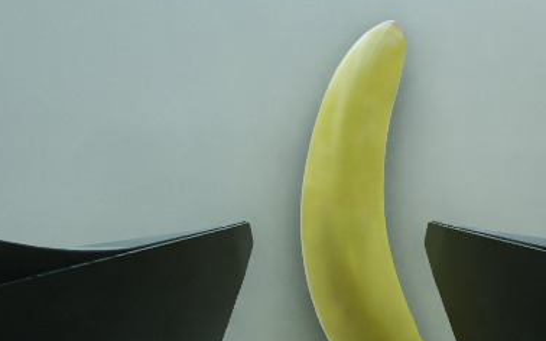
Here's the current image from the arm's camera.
Depth of the banana near 351,201 from the viewer (centimeters)? Answer: 12.0 centimeters.
Estimate the distance from the camera to the point at 438,110. I need it in centimeters. Answer: 15.9 centimeters.
closest to cam between the point at 41,179 and the point at 374,137? Answer: The point at 374,137.
Distance from the point at 41,179 to the point at 374,137 (centimeters)? Answer: 17.5 centimeters.
camera to the point at 353,185 distance pls
I need it in centimeters. Answer: 12.1 centimeters.
